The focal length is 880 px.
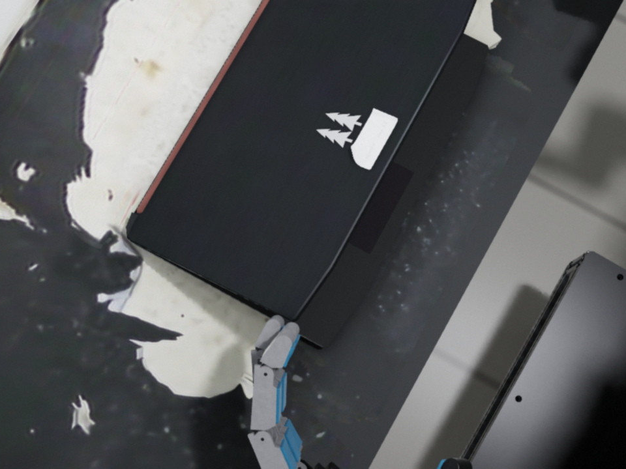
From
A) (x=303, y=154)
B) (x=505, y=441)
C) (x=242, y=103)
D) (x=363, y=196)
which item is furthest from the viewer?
(x=505, y=441)

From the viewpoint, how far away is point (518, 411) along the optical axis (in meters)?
1.307

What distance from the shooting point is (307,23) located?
976 mm

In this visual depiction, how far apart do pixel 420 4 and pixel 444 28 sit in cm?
4.6

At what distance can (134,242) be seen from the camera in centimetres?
96.5

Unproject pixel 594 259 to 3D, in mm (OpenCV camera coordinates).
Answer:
(435, 39, 1348)

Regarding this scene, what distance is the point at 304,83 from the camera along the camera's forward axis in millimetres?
941

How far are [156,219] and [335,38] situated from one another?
275 millimetres

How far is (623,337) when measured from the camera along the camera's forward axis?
1324 millimetres

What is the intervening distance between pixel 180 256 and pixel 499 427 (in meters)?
0.623

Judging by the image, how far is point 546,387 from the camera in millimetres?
1313

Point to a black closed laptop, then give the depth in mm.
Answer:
(307, 167), 892 mm

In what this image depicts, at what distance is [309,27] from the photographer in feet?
3.189

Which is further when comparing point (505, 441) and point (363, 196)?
point (505, 441)

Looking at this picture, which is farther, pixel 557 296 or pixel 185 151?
pixel 557 296

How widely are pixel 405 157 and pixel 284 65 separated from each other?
0.169 meters

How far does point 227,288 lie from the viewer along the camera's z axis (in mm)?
879

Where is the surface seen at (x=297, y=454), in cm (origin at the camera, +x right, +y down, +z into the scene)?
(-1.4, 19.8, 79.2)
